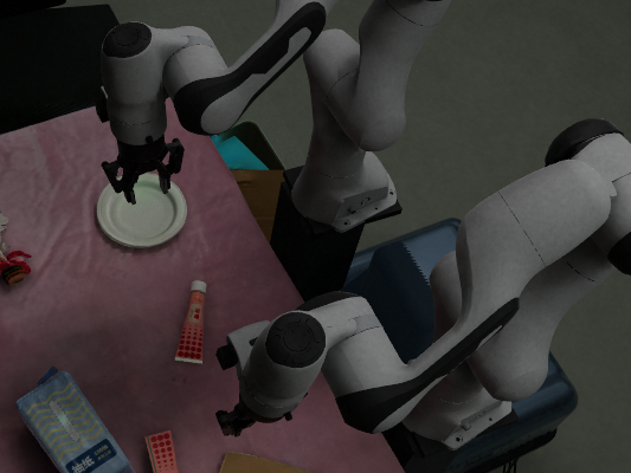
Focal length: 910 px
Does point x=605, y=129 or the feather shuttlecock toy at x=15, y=270 sit farther from the camera?
The feather shuttlecock toy at x=15, y=270 is the more distant one.
Does point x=530, y=229 or point x=341, y=183 sit farther from the camera?
Point x=341, y=183 is the more distant one.
What's the z-distance of point x=242, y=174 from the camera? Report lengths in m. No need to be exact.
Somewhere near 2.3 m.
I want to know how far the pink toothpaste tube at x=191, y=341 is from the camera. Report lengths in m. No need to be exact.
About 1.7 m.
is point x=62, y=169 further away than 2.9 m from cam
no
Where along the depth axis is point x=433, y=459, counting from the camera? Report lengths in m. No need to be exact.
Around 1.8 m.
From this vantage point, how far off is point x=168, y=286? Report lengths in m. No need to be exact.
Roughly 1.8 m from the viewpoint.
